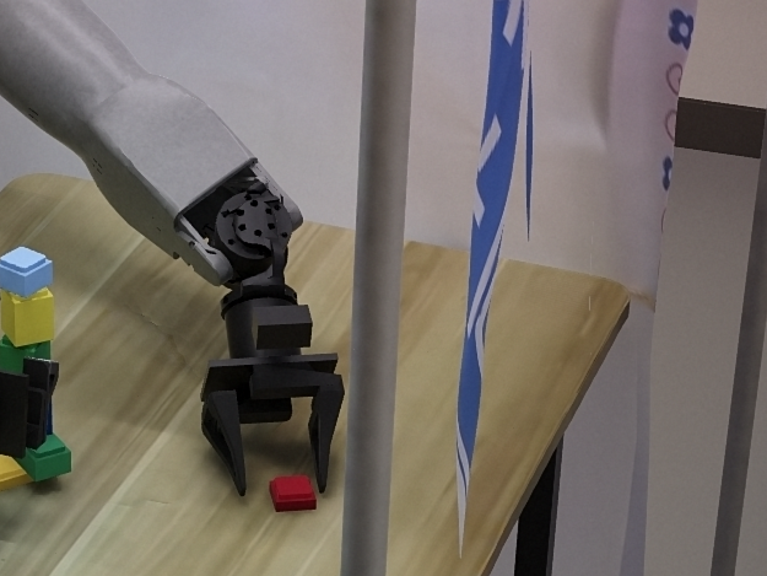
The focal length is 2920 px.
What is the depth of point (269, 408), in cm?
231.4
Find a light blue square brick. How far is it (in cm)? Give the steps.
Position in the image: (10, 269)
Edge pixels: (12, 250), (35, 292)
Span in the image = √((35 - 12)² + (292 - 250)²) = 48 px
Physical span ≈ 3.7 cm
Depth = focal length · physical span / span in the image = 2920 · 3.7 / 48 = 225.1 cm
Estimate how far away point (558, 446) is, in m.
2.632
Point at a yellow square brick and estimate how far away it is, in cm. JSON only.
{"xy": [39, 306], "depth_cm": 222.1}
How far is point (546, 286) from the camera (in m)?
2.583
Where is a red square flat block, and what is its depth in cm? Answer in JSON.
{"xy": [291, 490], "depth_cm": 226.1}
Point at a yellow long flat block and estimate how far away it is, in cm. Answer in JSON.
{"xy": [7, 474], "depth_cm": 228.3}
